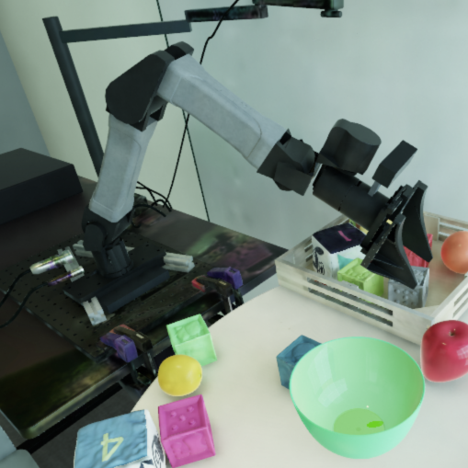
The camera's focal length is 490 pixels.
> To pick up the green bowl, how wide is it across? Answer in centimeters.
roughly 15.3 cm
